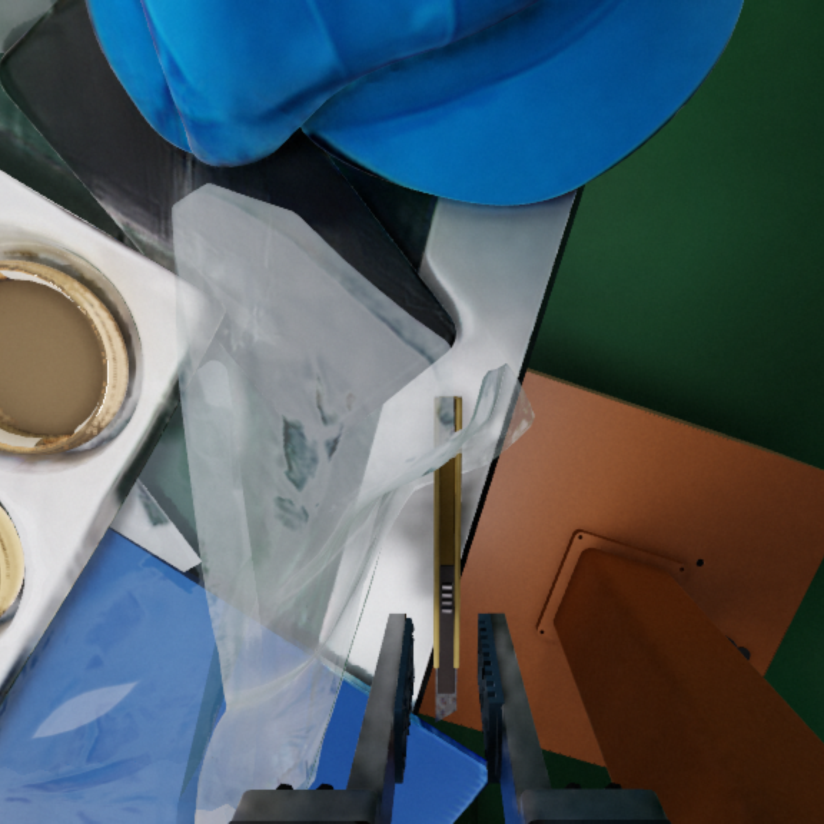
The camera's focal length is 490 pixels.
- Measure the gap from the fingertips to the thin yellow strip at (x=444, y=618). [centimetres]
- The thin yellow strip at (x=444, y=618) is 2.9 centimeters away.
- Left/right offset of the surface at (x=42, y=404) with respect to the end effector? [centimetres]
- About 14.6 centimeters to the left, I think.
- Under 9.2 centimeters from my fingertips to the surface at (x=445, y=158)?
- no
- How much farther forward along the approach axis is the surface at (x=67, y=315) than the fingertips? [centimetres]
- Close to 2.3 centimeters.
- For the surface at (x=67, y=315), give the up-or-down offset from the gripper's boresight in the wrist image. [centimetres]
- Go 11.2 centimeters up.
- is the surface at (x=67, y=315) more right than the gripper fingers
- no
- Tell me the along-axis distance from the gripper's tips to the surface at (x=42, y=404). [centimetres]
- 2.3 centimeters in the pointing direction.
